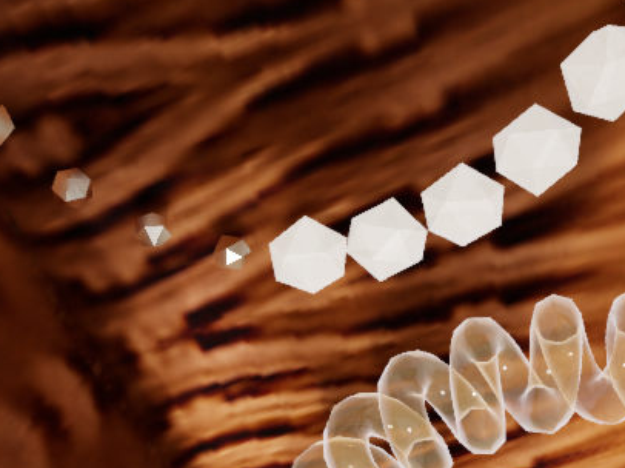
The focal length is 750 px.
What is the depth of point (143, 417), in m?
0.065
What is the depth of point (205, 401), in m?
0.064
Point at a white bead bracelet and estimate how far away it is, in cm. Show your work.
Pixel: (404, 239)
Edge pixels: (274, 271), (503, 195)
Apparent size = √((503 − 274)² + (271 − 195)²) = 241 px
Real size ≈ 1.6 cm
Depth = focal length × real size / apparent size = 750 × 1.6 / 241 = 5.0 cm
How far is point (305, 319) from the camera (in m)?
0.060
